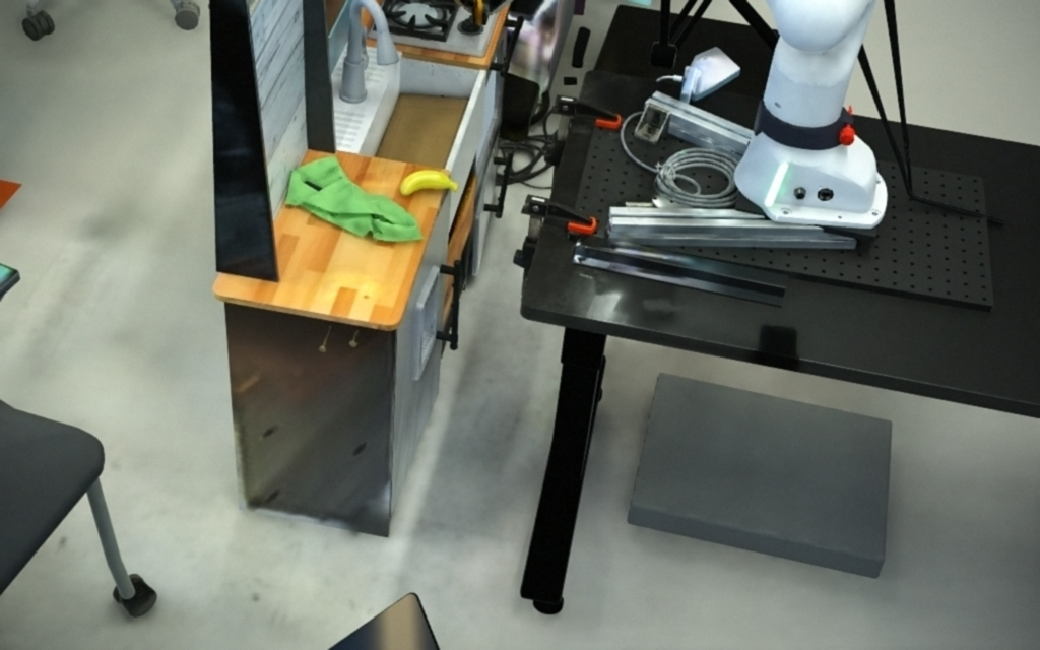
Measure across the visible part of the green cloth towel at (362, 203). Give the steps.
Real size ~ 23.4 cm
Opposite edges: (291, 172), (418, 227)
Size in pixels = sqrt((418 - 291)**2 + (227 - 172)**2) = 138 px
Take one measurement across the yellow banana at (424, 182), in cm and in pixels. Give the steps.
Real size ~ 8.3 cm
Opposite edges: (402, 183), (451, 181)
Size in pixels = sqrt((451 - 402)**2 + (183 - 181)**2) = 49 px
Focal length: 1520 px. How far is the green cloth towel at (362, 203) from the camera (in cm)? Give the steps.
Depth = focal length * real size / size in pixels = 1520 * 23.4 / 138 = 257.7 cm
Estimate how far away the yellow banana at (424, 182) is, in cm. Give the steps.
Depth = focal length * real size / size in pixels = 1520 * 8.3 / 49 = 257.5 cm
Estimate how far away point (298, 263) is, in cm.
235.9
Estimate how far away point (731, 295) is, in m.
2.13
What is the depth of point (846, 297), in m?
2.15
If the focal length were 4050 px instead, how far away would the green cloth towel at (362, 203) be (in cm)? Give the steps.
Depth = focal length * real size / size in pixels = 4050 * 23.4 / 138 = 686.7 cm
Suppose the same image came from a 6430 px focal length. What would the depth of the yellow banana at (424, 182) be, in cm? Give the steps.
Depth = focal length * real size / size in pixels = 6430 * 8.3 / 49 = 1089.2 cm
